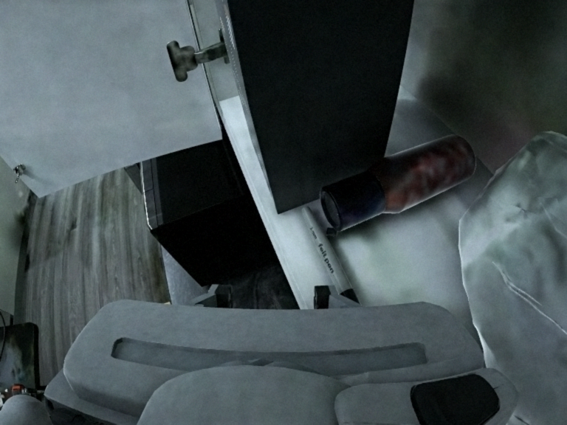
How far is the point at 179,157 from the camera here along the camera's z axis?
0.575 meters

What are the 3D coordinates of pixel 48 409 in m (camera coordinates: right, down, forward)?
(-0.101, 0.085, 0.068)

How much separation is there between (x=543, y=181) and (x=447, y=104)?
0.235 metres

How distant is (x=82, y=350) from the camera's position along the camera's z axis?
94 millimetres

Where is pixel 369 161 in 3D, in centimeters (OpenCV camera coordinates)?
(8.1, -4.8, 25.3)

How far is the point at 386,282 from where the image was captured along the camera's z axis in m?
0.220

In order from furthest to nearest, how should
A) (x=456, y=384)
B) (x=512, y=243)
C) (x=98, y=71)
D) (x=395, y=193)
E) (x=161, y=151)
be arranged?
(x=161, y=151) → (x=98, y=71) → (x=395, y=193) → (x=512, y=243) → (x=456, y=384)

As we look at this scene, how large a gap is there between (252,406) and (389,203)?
0.202m

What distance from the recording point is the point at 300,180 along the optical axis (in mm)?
235

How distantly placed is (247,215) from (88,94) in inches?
14.57

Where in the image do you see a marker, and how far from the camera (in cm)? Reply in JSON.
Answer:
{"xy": [322, 240], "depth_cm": 23.3}

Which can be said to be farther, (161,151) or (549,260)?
(161,151)

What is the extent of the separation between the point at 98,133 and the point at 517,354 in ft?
1.746

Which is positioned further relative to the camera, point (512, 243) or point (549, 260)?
point (512, 243)

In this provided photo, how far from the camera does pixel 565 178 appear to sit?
0.348 ft

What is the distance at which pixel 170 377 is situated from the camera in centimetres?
8.9

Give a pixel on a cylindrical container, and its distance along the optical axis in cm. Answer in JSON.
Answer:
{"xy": [362, 193], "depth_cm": 21.7}

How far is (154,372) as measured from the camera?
0.296 feet

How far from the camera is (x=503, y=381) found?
0.198 ft
